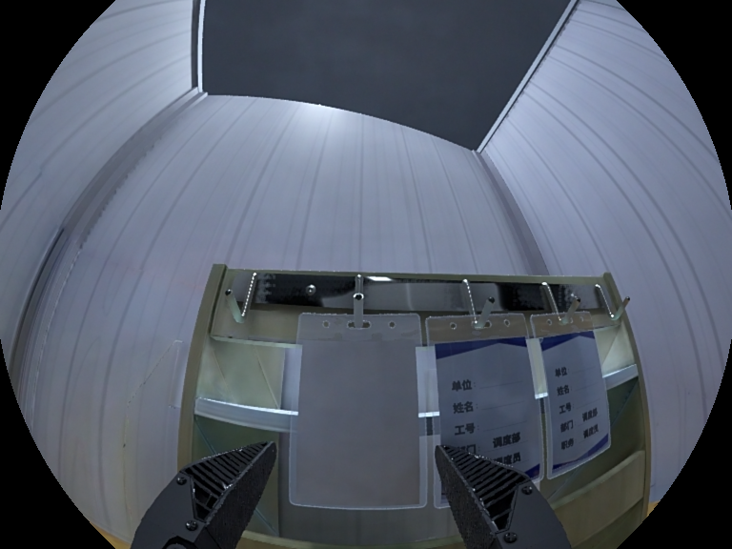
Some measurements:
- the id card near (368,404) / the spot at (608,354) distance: 26.6 centimetres
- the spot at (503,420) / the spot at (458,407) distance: 3.1 centimetres
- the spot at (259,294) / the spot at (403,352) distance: 10.7 centimetres
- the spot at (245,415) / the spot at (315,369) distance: 5.6 centimetres
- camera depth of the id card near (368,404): 12.8 centimetres
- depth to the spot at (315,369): 13.8 centimetres
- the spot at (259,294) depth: 17.3 centimetres
